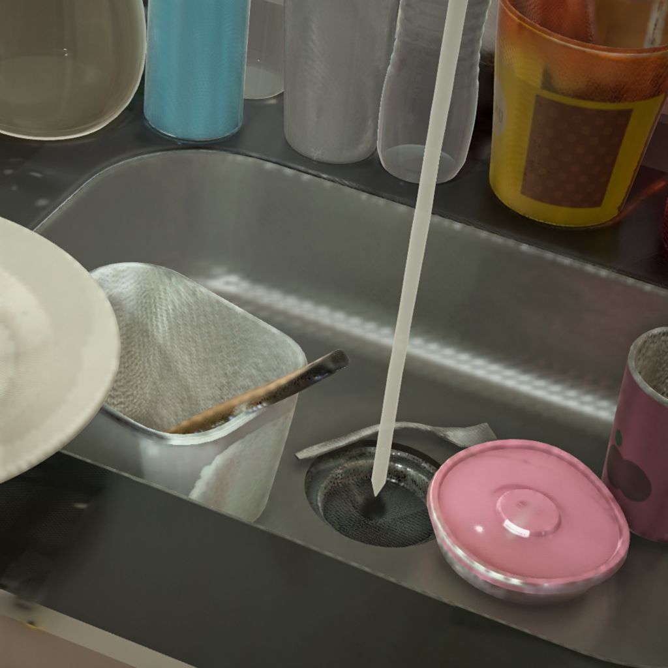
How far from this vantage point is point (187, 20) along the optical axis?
3.210 feet

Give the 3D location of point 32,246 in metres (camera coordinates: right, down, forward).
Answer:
(-0.157, -0.045, 0.845)

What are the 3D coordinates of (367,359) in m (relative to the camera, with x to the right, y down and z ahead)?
(0.021, 0.016, 1.030)

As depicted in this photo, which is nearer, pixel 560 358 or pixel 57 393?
pixel 57 393

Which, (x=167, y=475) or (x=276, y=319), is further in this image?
(x=276, y=319)

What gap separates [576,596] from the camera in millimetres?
881

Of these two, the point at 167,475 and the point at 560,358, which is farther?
the point at 560,358

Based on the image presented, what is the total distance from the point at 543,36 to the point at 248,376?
25.7 cm

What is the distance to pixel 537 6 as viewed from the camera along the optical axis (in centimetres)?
100.3

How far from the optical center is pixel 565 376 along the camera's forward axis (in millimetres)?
1008

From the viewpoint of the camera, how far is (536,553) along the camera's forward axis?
86.9cm

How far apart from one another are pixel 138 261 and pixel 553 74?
0.294 metres

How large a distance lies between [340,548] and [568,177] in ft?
0.868

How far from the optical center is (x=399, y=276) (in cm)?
102.2

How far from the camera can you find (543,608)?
2.866ft

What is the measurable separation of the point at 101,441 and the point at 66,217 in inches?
7.49

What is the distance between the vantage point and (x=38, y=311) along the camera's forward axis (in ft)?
2.653
